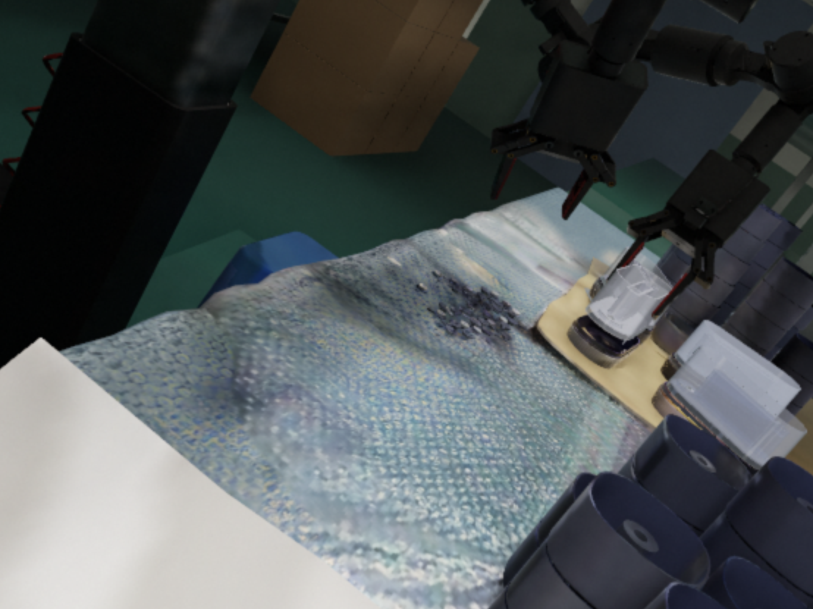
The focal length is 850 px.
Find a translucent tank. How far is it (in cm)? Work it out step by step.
Pixel: (768, 433)
Edges: (684, 363), (787, 454)
Apparent size = √((787 − 684)² + (454 − 363)²) = 137 px
Actual size ≈ 16.0 cm
Depth = focal length × actual size ÷ apparent size = 850 × 16.0 ÷ 137 = 99.3 cm
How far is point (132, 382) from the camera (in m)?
0.555
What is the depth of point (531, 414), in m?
0.871
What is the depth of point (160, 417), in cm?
54.1
